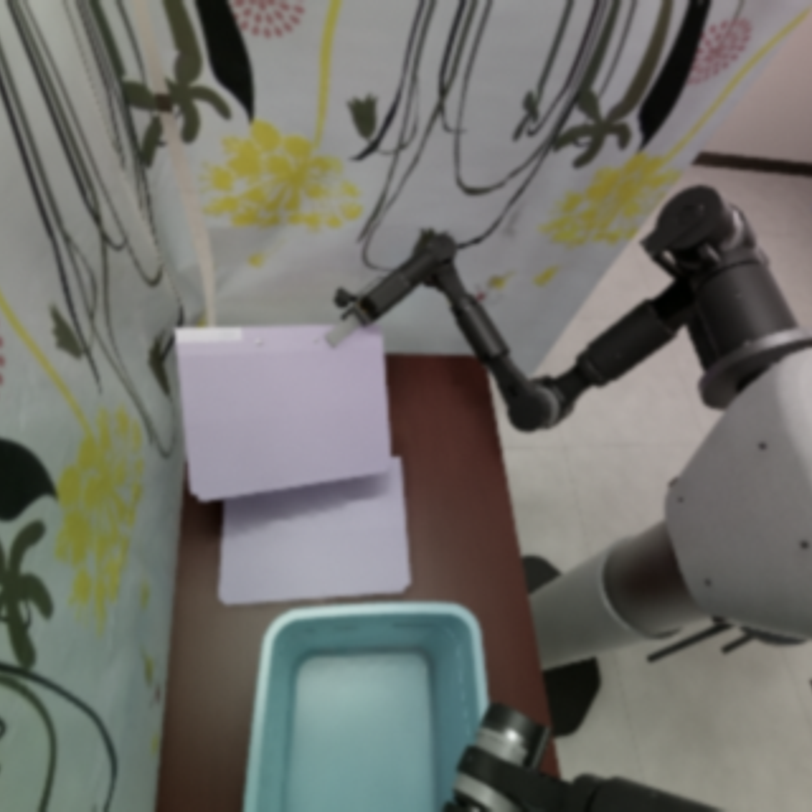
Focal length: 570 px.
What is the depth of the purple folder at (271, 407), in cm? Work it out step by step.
True size ≈ 31.9 cm
Edge pixels: (182, 414), (387, 400)
Size in pixels = √((387 - 182)² + (414 - 400)²) = 205 px
Distance = focal length × true size / size in pixels = 570 × 31.9 / 205 = 88.7 cm
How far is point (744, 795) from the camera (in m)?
1.627
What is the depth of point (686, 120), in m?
0.896
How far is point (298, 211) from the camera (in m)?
0.983
